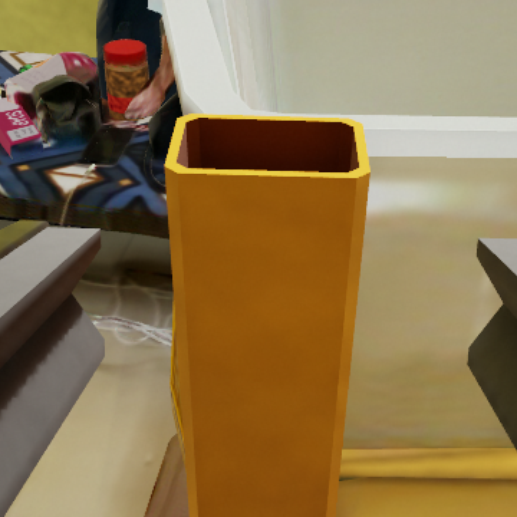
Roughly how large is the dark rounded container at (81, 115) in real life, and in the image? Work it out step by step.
Real span ≈ 14.0 cm
Edges: (61, 74), (73, 146)
Span in pixels = √((73 - 61)² + (146 - 74)²) = 73 px
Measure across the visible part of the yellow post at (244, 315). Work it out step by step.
Real span ≈ 3.3 cm
Edges: (175, 315), (356, 315)
Span in pixels = 356 - 175 = 181 px
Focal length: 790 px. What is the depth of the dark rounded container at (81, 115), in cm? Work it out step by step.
Depth = focal length · real span / span in pixels = 790 · 14.0 / 73 = 151.5 cm
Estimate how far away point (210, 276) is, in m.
0.139
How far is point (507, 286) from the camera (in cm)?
9.7
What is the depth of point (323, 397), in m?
0.157
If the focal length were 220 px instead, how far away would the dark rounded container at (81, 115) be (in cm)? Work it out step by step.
Depth = focal length · real span / span in pixels = 220 · 14.0 / 73 = 42.2 cm
